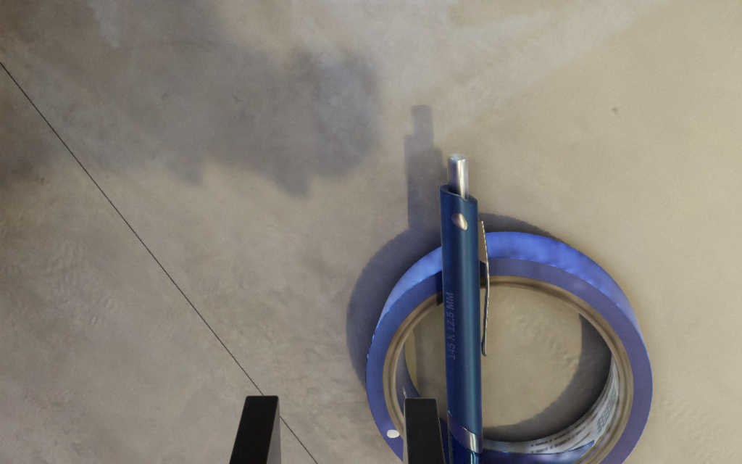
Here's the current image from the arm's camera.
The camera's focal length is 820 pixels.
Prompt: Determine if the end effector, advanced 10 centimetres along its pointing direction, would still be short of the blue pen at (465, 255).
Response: No.

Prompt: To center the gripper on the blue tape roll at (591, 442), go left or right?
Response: Relative to the end effector, the blue tape roll at (591, 442) falls on the right.

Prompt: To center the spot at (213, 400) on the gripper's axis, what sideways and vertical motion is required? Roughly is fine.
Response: To center the spot at (213, 400) on the tool axis, the gripper moves 6 centimetres left and 7 centimetres down.

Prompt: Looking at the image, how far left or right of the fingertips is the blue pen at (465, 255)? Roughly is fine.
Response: I need to move sideways to line up with the blue pen at (465, 255), and the move is 4 centimetres right.

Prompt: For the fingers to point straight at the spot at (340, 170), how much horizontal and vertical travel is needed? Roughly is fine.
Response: To point right at the spot at (340, 170), I need to shift 0 centimetres left and 3 centimetres up.

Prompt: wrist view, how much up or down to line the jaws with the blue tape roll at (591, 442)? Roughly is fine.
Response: In the tool frame, the up-or-down offset from the tool line to the blue tape roll at (591, 442) is 6 centimetres down.

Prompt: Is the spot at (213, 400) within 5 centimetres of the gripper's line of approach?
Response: No.

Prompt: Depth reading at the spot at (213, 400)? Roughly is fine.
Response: The camera is separated from the spot at (213, 400) by 33 centimetres.

